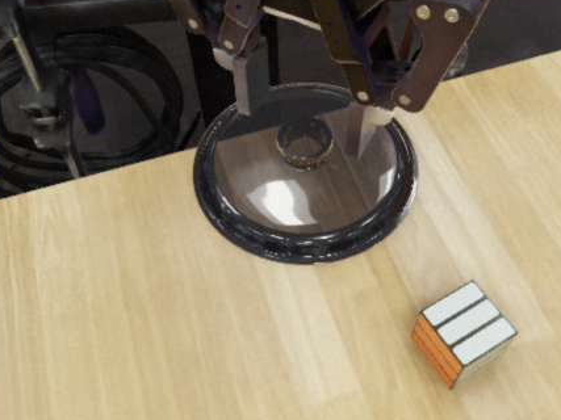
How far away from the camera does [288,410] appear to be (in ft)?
0.928

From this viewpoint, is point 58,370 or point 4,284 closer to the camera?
point 58,370

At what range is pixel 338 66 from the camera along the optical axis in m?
1.430

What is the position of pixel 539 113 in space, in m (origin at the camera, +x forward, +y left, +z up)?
(0.371, -0.151, 0.056)

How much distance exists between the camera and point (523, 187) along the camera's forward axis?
1.126 feet

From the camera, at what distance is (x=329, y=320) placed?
30.5 cm

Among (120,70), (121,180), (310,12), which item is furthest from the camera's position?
(120,70)

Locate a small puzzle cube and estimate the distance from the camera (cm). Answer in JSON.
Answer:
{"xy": [477, 324], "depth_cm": 27.0}

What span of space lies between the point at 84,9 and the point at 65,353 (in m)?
0.200

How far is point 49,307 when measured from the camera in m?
0.314

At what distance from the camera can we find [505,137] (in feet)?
1.188

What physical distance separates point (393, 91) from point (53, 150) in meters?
0.338

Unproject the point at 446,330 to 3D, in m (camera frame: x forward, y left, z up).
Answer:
(0.269, -0.070, -0.050)

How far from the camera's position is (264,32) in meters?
0.510

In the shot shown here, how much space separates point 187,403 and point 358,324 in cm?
8.6

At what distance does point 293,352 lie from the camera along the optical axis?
29.7 centimetres

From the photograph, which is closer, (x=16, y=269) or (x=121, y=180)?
(x=16, y=269)

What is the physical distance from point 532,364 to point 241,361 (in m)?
0.132
